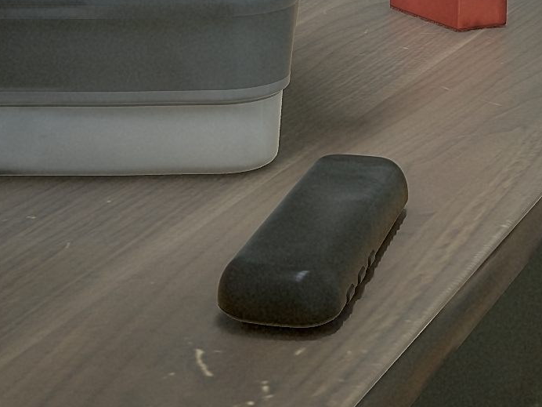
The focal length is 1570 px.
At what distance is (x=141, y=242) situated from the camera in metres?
0.59

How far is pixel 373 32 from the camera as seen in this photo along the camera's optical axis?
919mm

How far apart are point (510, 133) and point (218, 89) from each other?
15.3cm

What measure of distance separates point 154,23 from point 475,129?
0.18 meters

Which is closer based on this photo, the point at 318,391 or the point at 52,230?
the point at 318,391

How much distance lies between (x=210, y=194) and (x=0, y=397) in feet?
0.64

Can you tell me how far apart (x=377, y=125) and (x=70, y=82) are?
6.41 inches

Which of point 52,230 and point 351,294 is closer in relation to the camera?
point 351,294

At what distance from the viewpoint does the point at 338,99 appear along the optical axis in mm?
779

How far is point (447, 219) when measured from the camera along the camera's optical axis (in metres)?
0.61

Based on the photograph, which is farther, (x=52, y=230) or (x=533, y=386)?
(x=533, y=386)

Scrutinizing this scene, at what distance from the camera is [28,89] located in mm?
644

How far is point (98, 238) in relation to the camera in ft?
1.95

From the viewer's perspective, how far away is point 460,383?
5.486 ft

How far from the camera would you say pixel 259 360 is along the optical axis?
1.607ft

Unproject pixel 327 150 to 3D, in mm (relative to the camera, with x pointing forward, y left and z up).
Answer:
(699, -25, 24)

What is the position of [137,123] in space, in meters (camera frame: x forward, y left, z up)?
(0.653, 0.055, 0.033)
